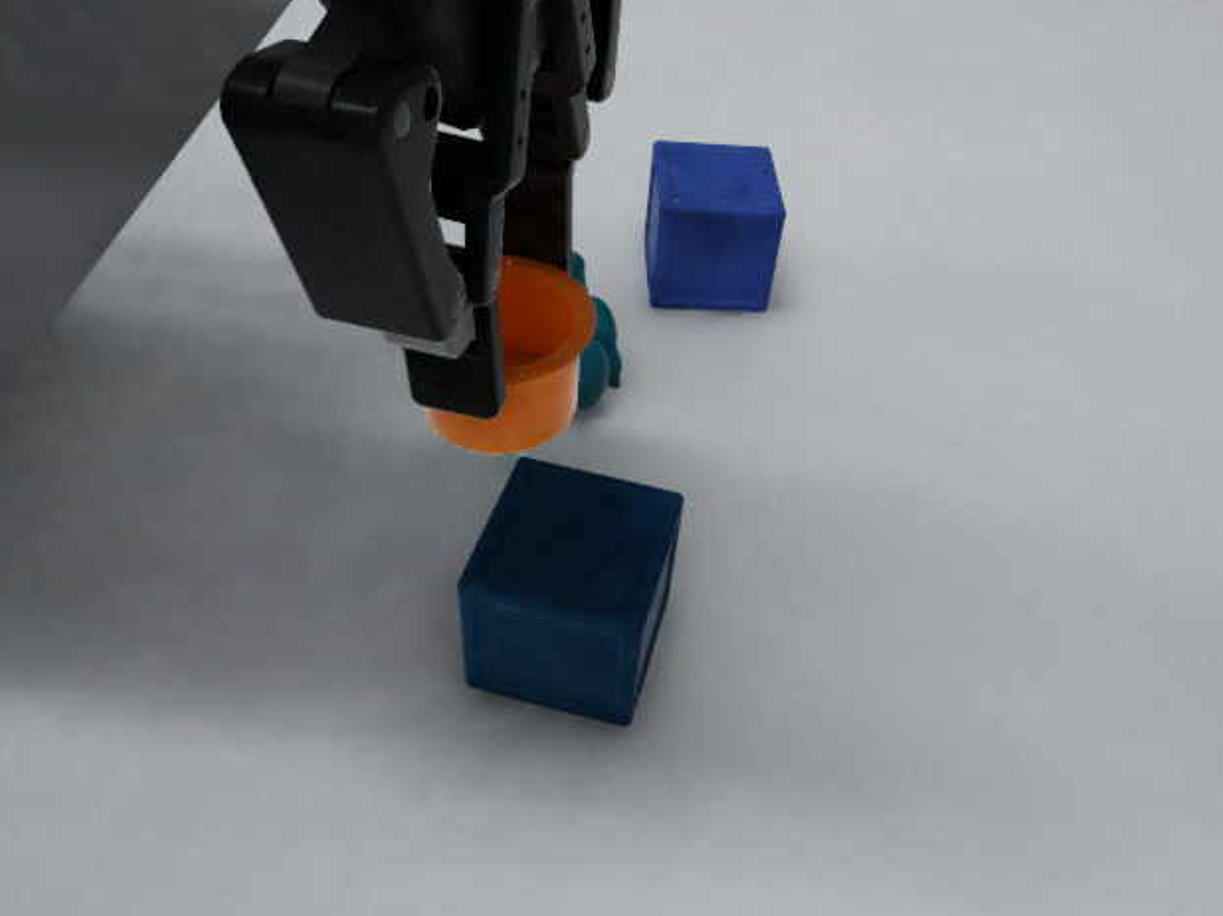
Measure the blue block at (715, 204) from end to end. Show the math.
Actual span ≈ 7.4 cm
Endpoints: (709, 310), (719, 144)
Apparent span = √((719 − 709)² + (310 − 144)²) = 166 px
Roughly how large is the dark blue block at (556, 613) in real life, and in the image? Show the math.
Actual span ≈ 7.4 cm
Endpoints: (534, 704), (592, 472)
Apparent span = √((592 − 534)² + (704 − 472)²) = 239 px
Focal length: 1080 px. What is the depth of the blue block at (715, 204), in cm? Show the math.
Depth = focal length × actual span / apparent span = 1080 × 7.4 / 166 = 48.1 cm
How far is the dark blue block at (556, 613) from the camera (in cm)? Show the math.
Depth = focal length × actual span / apparent span = 1080 × 7.4 / 239 = 33.4 cm
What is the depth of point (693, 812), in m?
0.323
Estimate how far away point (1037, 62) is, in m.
0.709
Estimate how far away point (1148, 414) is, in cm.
47.4
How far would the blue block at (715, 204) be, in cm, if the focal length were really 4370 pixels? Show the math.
Depth = focal length × actual span / apparent span = 4370 × 7.4 / 166 = 194.8 cm
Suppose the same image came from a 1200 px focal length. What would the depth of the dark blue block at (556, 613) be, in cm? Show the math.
Depth = focal length × actual span / apparent span = 1200 × 7.4 / 239 = 37.2 cm
